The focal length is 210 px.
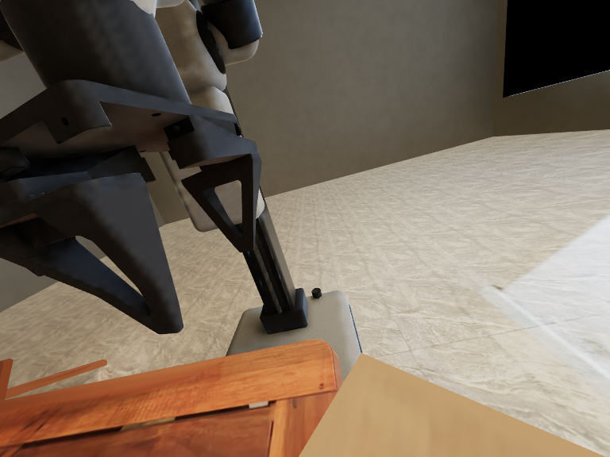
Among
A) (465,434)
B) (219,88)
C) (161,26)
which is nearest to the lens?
(465,434)

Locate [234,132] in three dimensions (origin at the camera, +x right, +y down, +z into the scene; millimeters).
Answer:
(-49, -67, 149)

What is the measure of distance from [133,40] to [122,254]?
0.092m

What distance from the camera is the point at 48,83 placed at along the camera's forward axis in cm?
8.8

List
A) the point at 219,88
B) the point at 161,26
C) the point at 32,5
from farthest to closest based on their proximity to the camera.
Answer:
1. the point at 219,88
2. the point at 161,26
3. the point at 32,5

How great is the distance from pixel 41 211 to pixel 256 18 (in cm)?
50.6

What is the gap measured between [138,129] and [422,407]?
15.8 centimetres

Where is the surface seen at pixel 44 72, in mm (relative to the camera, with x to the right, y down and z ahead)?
(-106, -63, 86)

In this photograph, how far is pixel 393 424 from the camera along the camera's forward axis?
0.208ft

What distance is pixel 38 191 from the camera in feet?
0.213

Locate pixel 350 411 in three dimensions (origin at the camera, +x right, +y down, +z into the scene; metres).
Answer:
(0.015, 0.060, 0.070)

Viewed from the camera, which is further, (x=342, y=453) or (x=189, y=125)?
(x=189, y=125)

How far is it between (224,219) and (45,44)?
0.121 m

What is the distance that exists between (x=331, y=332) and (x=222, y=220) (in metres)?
0.658

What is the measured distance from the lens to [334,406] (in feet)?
0.238

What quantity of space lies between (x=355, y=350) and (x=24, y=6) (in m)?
0.764

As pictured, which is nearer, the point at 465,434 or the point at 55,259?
the point at 465,434

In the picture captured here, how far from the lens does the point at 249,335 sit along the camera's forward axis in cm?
80.0

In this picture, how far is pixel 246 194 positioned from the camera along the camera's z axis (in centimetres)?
16.8

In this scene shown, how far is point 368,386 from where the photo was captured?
0.240 ft

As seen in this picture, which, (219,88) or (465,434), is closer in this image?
(465,434)

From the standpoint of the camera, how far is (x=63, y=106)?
6.4cm

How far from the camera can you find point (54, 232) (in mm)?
79
